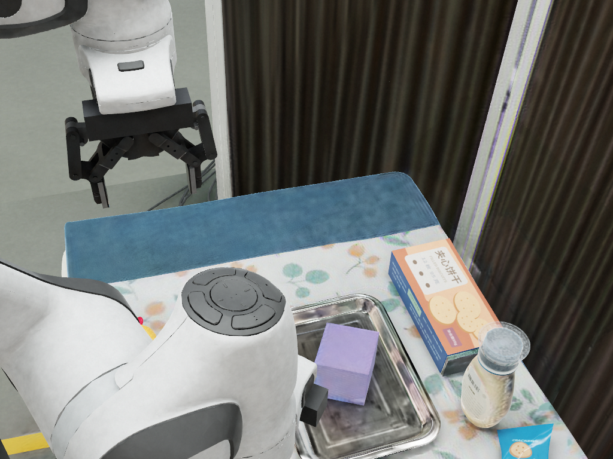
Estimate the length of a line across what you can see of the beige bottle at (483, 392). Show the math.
Actual span ~ 6.6 cm
Opposite edges: (462, 384), (511, 404)
Span in the image = sqrt((511 - 462)**2 + (404 - 384)**2) = 53 px
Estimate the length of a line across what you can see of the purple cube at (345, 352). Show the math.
Actual span ~ 9.7 cm
Opposite edges: (337, 400), (351, 326)
Span in the image = sqrt((351 - 337)**2 + (400 - 326)**2) = 75 px
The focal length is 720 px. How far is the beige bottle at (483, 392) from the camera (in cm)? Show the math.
Distance = focal length * actual span / span in the image = 720 * 6.6 / 53 = 89.7 cm
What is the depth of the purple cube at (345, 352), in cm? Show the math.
Distance = focal length * actual span / span in the image = 720 * 9.7 / 75 = 93.1 cm
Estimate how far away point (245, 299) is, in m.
0.478
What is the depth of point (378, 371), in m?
0.973
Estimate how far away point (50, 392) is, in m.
0.470
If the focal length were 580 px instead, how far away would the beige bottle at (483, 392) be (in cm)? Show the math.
Distance = focal length * actual span / span in the image = 580 * 6.6 / 53 = 72.2 cm
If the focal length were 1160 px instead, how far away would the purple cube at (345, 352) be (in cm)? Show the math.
Distance = focal length * actual span / span in the image = 1160 * 9.7 / 75 = 150.0 cm
